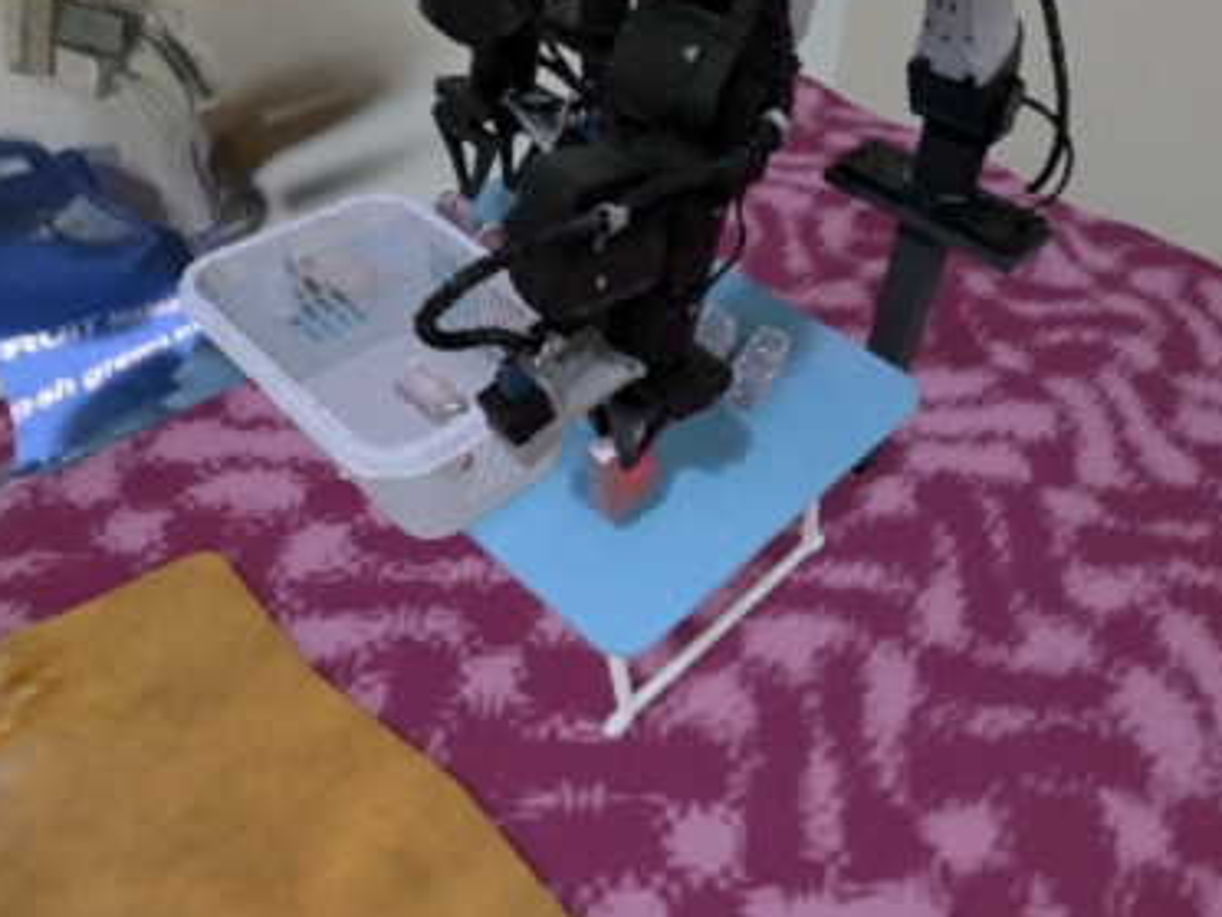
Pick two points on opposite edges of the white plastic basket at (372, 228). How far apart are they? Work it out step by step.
Actual size ≈ 28.7 cm
Edge pixels: (279, 224), (530, 482)
Size in pixels = sqrt((530 - 279)^2 + (482 - 224)^2) = 360 px
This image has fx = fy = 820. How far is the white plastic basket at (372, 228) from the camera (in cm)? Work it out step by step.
Depth = focal length * actual size / size in pixels = 820 * 28.7 / 360 = 65.4 cm
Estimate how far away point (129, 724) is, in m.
0.754
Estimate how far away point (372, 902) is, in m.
0.676
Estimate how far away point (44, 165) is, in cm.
89.7
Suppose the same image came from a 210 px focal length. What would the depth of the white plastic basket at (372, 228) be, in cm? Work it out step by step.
Depth = focal length * actual size / size in pixels = 210 * 28.7 / 360 = 16.7 cm
